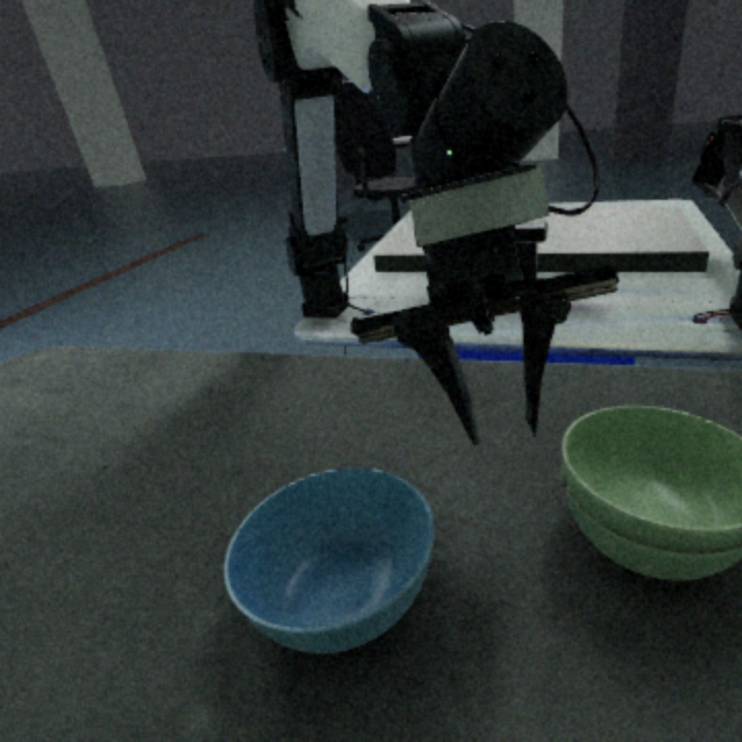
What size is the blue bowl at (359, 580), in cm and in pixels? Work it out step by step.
Real size ≈ 13.3 cm
Opposite edges: (259, 630), (407, 482)
Size in pixels = √((407 - 259)² + (630 - 482)²) = 209 px
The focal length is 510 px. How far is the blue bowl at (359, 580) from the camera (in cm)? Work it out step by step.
Distance = focal length × real size / size in pixels = 510 × 13.3 / 209 = 32.5 cm
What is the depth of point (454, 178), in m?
0.302
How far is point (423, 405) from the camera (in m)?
0.553
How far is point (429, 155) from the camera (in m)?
0.303
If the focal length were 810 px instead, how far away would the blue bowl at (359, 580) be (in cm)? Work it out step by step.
Distance = focal length × real size / size in pixels = 810 × 13.3 / 209 = 51.5 cm
